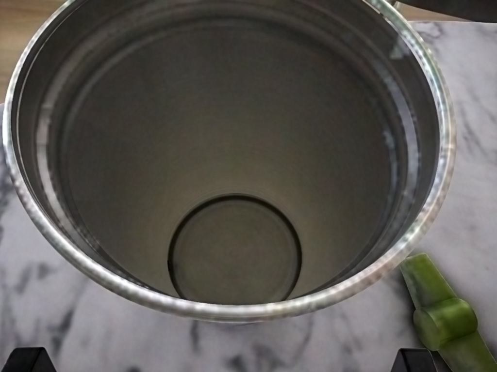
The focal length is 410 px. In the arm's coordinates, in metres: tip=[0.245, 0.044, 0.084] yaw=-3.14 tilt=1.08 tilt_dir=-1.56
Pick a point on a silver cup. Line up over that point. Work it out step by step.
Silver cup: at (261, 153)
Spot straight below the gripper: (235, 348)
Offset right in the picture ≈ 0.012 m
Offset up in the picture ≈ 0.077 m
Picture right, in the arm's axes = (cos(yaw), sin(yaw)) = (cos(-3.14), sin(-3.14)) = (-1.000, -0.002)
Picture up, in the arm's axes = (-sin(yaw), cos(yaw)) = (0.002, -1.000)
Move = offset right * picture right + offset up * picture up = 0.012 * (-1.000, -0.002) + 0.077 * (0.002, -1.000) = (-0.012, -0.077) m
Goal = tip + move = (0.245, 0.044) + (-0.012, -0.077) = (0.233, -0.033) m
Distance to move = sqrt((-0.012)^2 + (-0.077)^2) = 0.078 m
Already lined up (within 0.02 m)? 0.078 >= 0.02, so no
